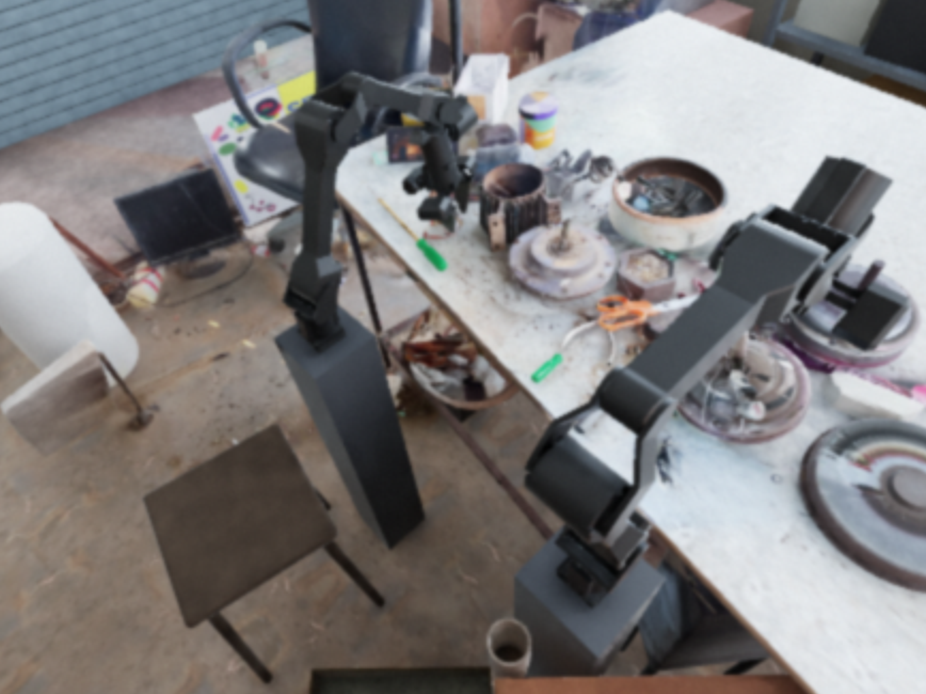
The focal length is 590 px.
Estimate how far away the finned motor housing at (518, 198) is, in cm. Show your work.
Physical size ≈ 14.7 cm
Edges: (480, 218), (548, 184)
Size in the image = sqrt((548 - 480)^2 + (218 - 184)^2) = 76 px
Depth = focal length * physical size / size in the image = 590 * 14.7 / 76 = 114.1 cm
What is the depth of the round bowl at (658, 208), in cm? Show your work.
Physical size ≈ 27.3 cm
Edges: (588, 165), (716, 228)
Size in the image = sqrt((716 - 588)^2 + (228 - 165)^2) = 143 px
Depth = focal length * physical size / size in the image = 590 * 27.3 / 143 = 112.6 cm
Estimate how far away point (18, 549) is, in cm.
183.2
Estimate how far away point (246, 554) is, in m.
1.212
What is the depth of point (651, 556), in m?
1.612
